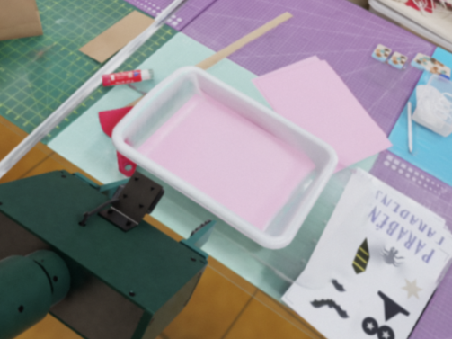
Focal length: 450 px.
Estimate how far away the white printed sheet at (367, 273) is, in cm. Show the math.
Real size ≈ 23.8 cm
Edge pixels: (316, 244), (425, 307)
Size in pixels = √((425 - 316)² + (307 - 244)²) = 126 px
Depth = focal length · real size / size in pixels = 450 · 23.8 / 126 = 85.0 cm
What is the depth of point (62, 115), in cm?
99.1
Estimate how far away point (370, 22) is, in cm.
136.2
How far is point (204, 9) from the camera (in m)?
1.270
